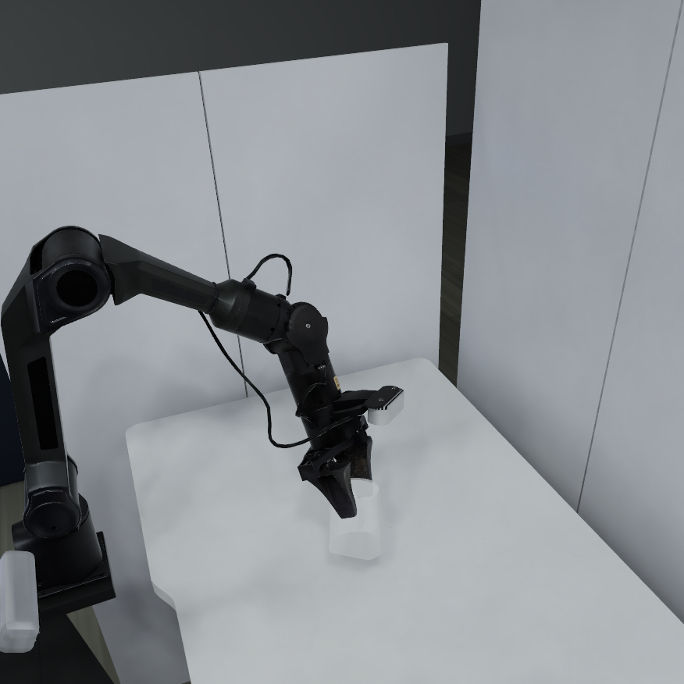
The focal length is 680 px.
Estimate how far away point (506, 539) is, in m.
0.956
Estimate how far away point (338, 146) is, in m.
1.109
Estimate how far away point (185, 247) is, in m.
1.110
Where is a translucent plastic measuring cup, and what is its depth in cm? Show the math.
Pixel: (344, 535)
Opposite edges: (356, 477), (356, 557)
Apparent size = 557 - 477 = 80 px
Physical size: about 9.7 cm
Depth = focal length * physical size / apparent size = 680 * 9.7 / 80 = 82.4 cm
